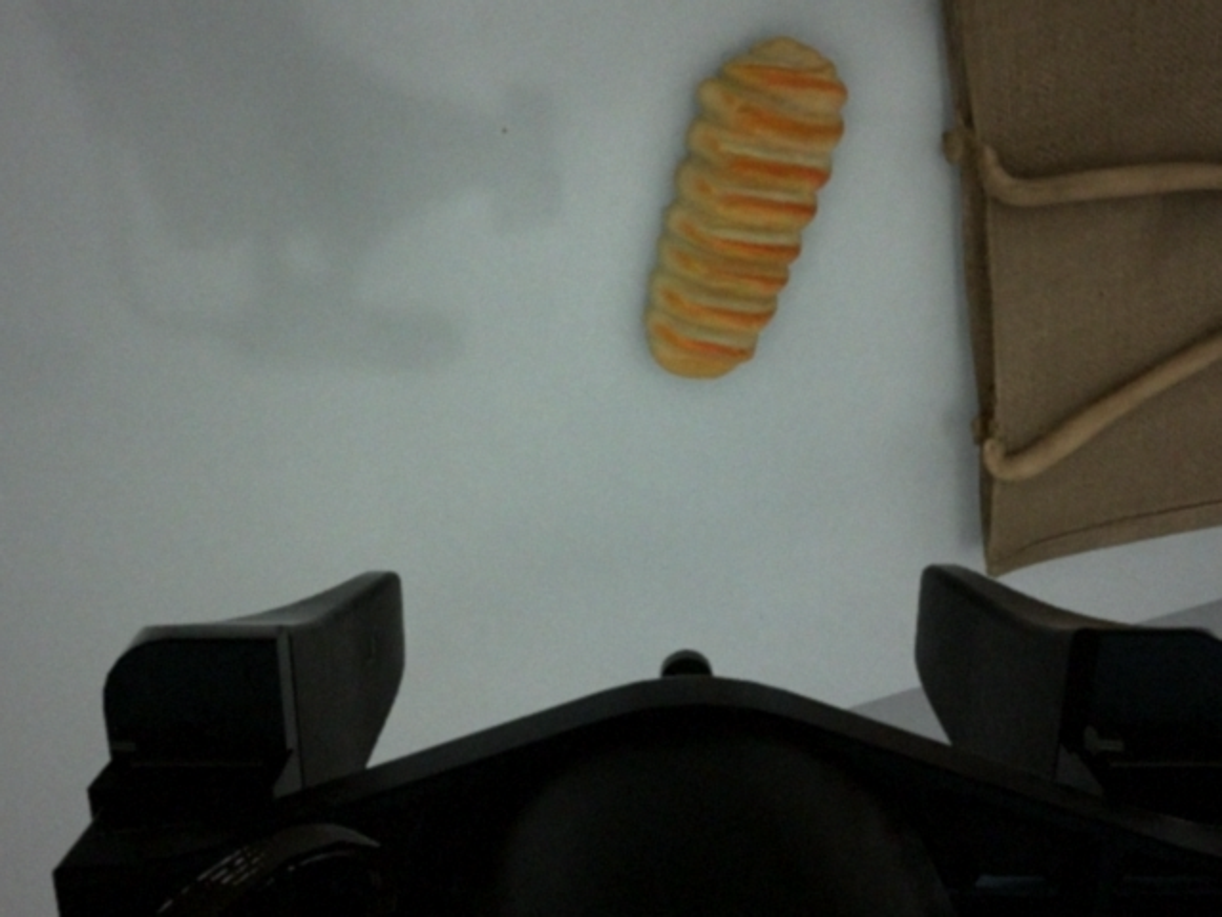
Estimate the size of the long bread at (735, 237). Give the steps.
True span ≈ 15.9 cm
Endpoints: (697, 378), (790, 38)
Span in the image = sqrt((790 - 697)^2 + (378 - 38)^2) = 352 px
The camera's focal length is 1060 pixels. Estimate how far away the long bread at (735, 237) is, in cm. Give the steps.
Distance from the camera = focal length * true span / span in the image = 1060 * 15.9 / 352 = 47.9 cm
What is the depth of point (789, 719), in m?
0.113
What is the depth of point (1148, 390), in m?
0.544
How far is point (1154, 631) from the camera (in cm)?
13.6
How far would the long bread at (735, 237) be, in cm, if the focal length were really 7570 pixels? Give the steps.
Distance from the camera = focal length * true span / span in the image = 7570 * 15.9 / 352 = 341.9 cm
